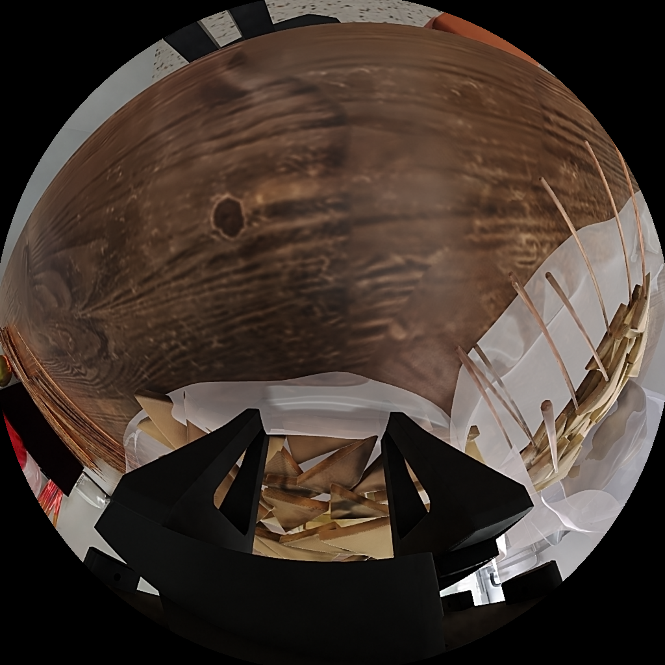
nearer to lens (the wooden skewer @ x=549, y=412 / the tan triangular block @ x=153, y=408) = wooden skewer
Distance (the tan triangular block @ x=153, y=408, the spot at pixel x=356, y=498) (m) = 0.125
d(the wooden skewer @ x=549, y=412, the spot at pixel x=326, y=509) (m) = 0.123
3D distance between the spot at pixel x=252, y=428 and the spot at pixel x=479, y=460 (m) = 0.123
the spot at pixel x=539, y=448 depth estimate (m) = 0.109
